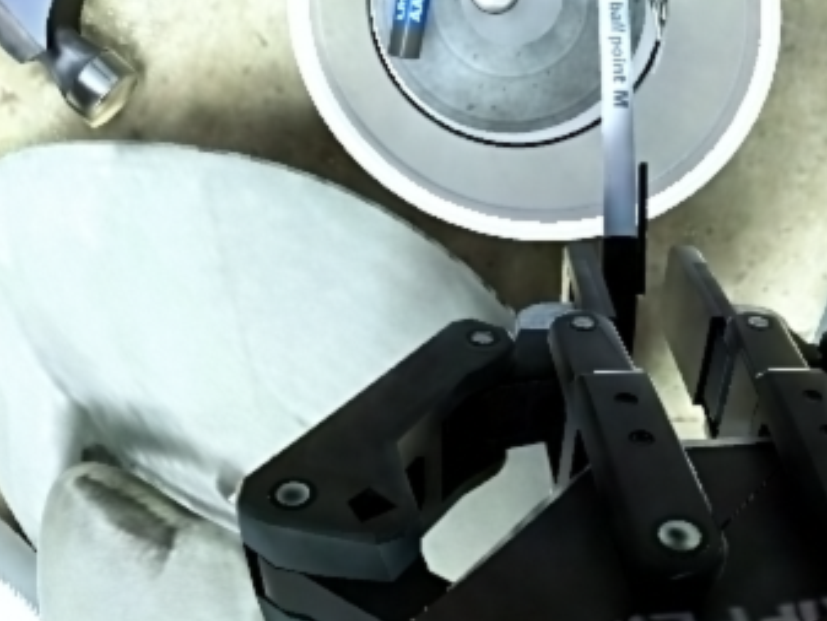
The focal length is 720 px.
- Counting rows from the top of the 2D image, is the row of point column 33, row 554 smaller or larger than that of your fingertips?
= Larger
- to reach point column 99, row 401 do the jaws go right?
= No
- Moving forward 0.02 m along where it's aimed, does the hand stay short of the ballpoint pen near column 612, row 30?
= Yes
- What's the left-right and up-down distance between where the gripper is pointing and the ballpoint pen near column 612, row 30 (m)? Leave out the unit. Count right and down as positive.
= -0.001, -0.056
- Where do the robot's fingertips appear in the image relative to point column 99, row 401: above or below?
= Above
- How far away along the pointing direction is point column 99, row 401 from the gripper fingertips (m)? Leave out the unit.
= 0.046
